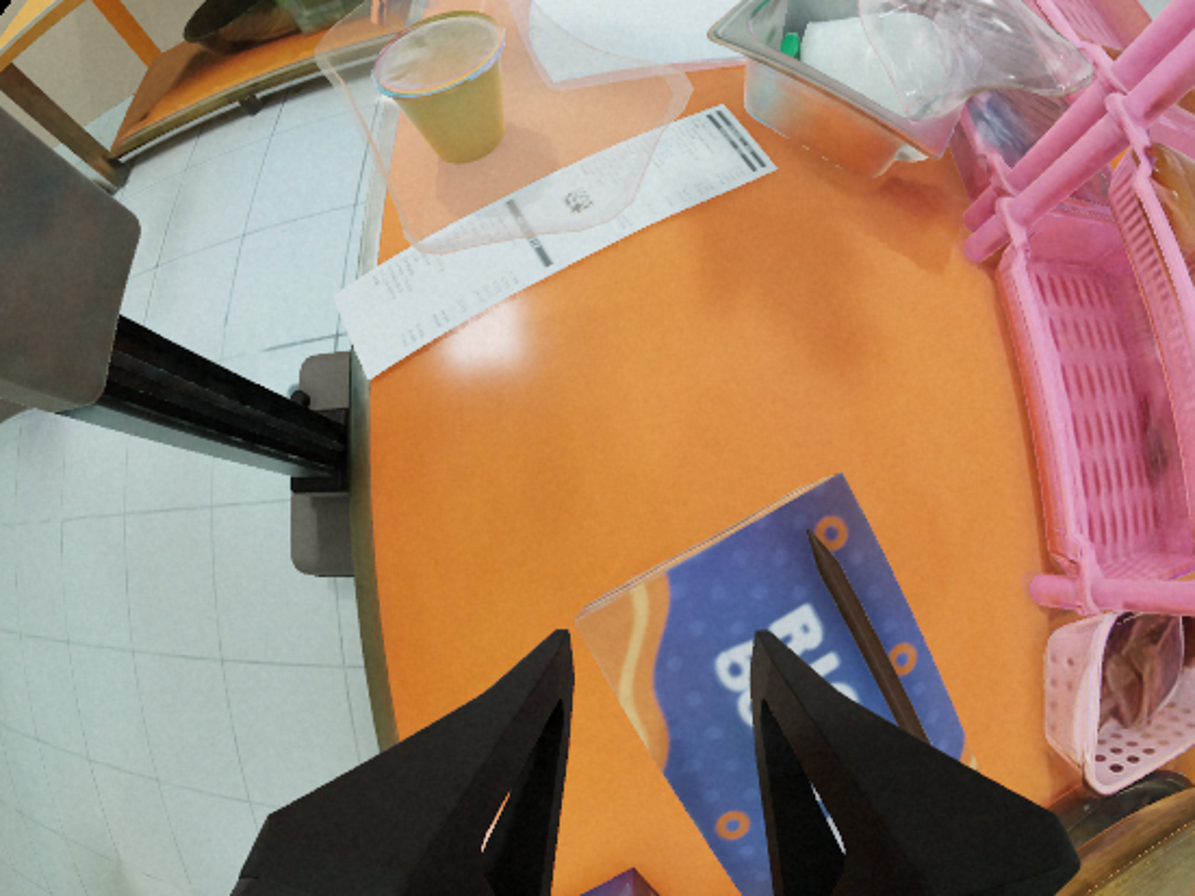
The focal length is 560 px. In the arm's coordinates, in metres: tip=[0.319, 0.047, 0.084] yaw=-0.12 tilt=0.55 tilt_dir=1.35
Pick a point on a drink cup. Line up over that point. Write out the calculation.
Drink cup: at (465, 55)
Going straight down, the gripper lands at: (649, 615)
Gap right in the image ≈ -0.121 m
Gap up in the image ≈ 0.325 m
Image right, in the arm's axes = (cos(yaw), sin(yaw)) = (cos(-0.12), sin(-0.12)) = (0.993, -0.120)
Image up, in the arm's axes = (-sin(yaw), cos(yaw)) = (0.120, 0.993)
Move = gap right × image right + gap up × image up = -0.121 × (0.993, -0.120) + 0.325 × (0.120, 0.993) = (-0.081, 0.337) m
Goal = tip + move = (0.319, 0.047) + (-0.081, 0.337) = (0.238, 0.384) m
Distance to move = √((-0.081)² + 0.337²) = 0.347 m
Lined up before moving (within 0.02 m)? 0.347 ≥ 0.02, so no
